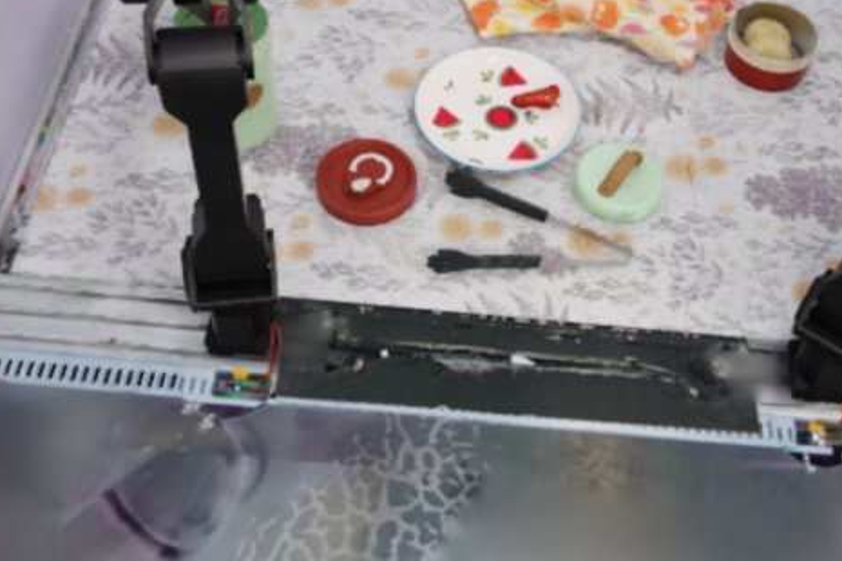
The green lid at (629, 187) is roughly 0.11 m across.
Going straight from the red lunch box at (737, 64) to the green lid at (629, 187) covers 0.26 m.
Seen from the camera, the white plate at (480, 109) lies at a depth of 1.50 m.
